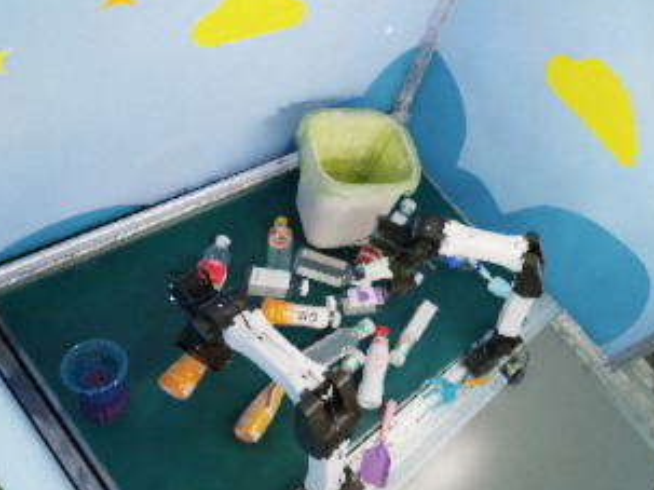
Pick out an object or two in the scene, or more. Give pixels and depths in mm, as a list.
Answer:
- clear plastic bottle (318,352): 1280 mm
- blue purple glass vase (102,406): 1081 mm
- lined trash bin (389,169): 1433 mm

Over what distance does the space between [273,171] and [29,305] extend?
605mm

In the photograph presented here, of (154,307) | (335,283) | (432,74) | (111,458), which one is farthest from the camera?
(432,74)

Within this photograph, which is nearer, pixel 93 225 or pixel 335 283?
pixel 93 225

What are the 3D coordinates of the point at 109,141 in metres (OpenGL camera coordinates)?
(-0.396, 0.193, -1.163)

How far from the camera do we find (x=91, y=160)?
1177mm

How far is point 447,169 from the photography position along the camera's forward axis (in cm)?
173.0

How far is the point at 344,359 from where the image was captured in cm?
134.4

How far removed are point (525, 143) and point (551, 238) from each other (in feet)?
0.947

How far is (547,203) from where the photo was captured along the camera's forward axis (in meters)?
1.472

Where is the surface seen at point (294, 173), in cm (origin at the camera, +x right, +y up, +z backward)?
(-7.5, 19.8, -161.1)

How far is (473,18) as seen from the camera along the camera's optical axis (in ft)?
4.674

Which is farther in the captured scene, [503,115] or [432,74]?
[432,74]

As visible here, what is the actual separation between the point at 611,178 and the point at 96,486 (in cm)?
132.4

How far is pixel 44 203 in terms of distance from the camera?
1194 mm

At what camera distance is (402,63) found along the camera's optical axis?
5.271 feet

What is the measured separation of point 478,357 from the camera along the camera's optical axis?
4.643ft

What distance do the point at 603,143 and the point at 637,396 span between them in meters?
0.775
